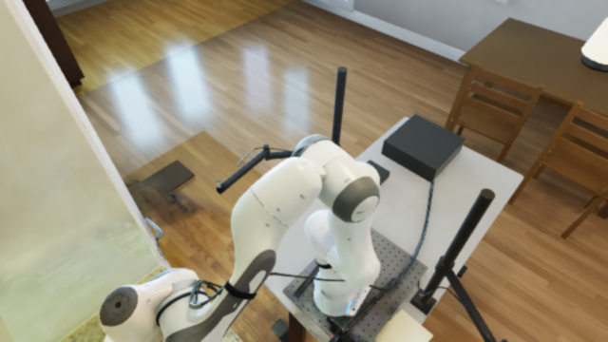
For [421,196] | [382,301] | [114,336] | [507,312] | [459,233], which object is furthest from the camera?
[507,312]

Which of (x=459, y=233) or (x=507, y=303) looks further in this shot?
(x=507, y=303)

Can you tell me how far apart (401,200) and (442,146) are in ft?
1.115

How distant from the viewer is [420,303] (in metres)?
1.242

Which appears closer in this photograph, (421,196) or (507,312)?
(421,196)

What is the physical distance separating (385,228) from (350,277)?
59.4 centimetres

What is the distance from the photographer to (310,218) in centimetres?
103.3

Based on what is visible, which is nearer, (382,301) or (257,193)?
(257,193)

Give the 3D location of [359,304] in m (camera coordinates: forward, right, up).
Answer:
(1.229, 0.189, -0.455)

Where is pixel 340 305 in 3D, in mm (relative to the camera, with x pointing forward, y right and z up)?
(1169, 118, -435)

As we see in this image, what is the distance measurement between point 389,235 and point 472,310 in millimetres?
516

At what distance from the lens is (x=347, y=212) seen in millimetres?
678

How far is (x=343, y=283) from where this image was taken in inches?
42.01

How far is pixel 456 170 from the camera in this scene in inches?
67.14

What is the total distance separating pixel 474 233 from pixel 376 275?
73.6 cm

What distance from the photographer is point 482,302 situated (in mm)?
2137

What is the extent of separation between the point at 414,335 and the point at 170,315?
2.851 ft

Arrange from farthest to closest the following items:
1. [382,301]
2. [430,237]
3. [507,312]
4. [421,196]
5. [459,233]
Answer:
[507,312]
[421,196]
[430,237]
[382,301]
[459,233]

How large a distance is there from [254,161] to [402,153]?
28.35 inches

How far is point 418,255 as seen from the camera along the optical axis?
1402 mm

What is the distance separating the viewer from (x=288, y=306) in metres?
1.265

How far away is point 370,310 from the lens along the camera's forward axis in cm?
124.0

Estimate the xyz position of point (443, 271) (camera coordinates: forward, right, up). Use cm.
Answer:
(105.7, 40.8, -29.4)
